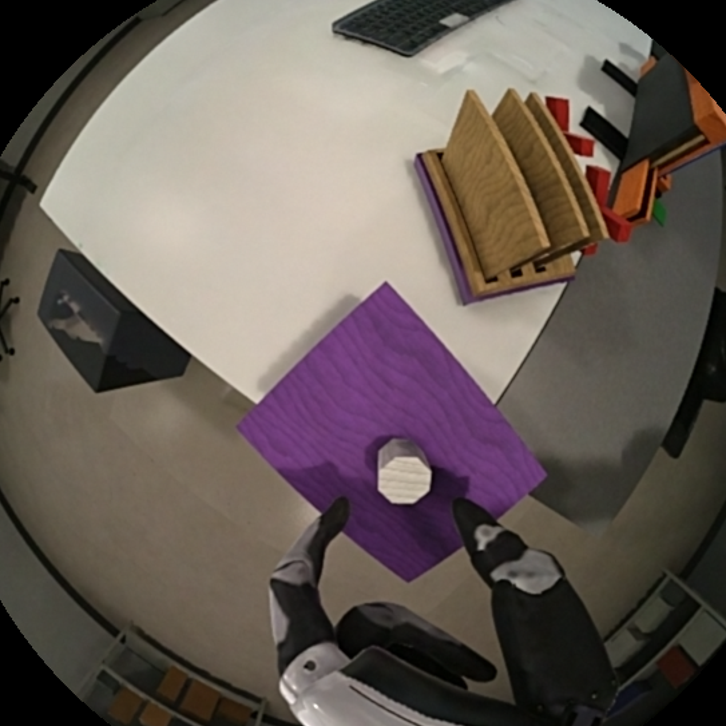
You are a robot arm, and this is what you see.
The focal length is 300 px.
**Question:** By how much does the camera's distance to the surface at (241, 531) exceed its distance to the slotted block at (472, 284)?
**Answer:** The depth offset of the surface at (241, 531) relative to the slotted block at (472, 284) is 863 mm.

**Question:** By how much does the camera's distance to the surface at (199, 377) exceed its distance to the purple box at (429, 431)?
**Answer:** The depth offset of the surface at (199, 377) relative to the purple box at (429, 431) is 898 mm.

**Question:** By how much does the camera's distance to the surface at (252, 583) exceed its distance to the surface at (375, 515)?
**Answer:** The depth offset of the surface at (252, 583) relative to the surface at (375, 515) is 949 mm.

